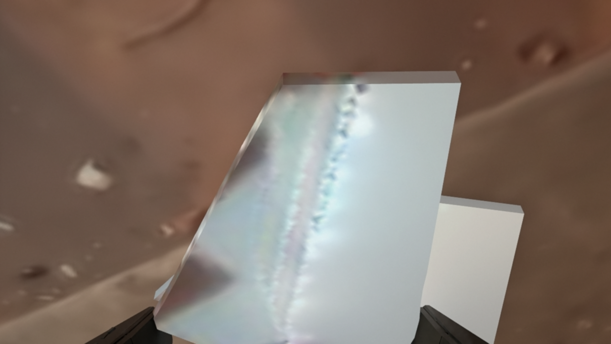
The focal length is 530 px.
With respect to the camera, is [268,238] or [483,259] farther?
[483,259]

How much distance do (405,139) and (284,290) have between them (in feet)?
0.12

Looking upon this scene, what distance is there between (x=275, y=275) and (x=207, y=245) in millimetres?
13

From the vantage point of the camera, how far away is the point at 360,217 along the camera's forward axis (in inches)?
3.14

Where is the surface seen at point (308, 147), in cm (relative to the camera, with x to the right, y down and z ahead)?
(0.0, -0.3, 7.0)

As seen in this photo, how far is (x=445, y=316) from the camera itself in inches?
3.63

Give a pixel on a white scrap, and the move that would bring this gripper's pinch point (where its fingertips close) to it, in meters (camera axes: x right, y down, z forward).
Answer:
(357, 170), offset (0.011, -0.024, -0.027)

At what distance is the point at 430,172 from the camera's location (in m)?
0.07

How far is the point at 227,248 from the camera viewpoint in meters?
0.08

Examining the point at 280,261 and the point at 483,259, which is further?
the point at 483,259

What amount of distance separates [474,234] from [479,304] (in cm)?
3.0

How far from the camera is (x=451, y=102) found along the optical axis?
67 mm

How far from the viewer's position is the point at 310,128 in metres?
0.07

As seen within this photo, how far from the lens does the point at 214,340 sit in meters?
0.10

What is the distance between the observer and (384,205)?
78 millimetres

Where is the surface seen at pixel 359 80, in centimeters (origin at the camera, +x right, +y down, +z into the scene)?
(0.7, -1.1, 6.5)
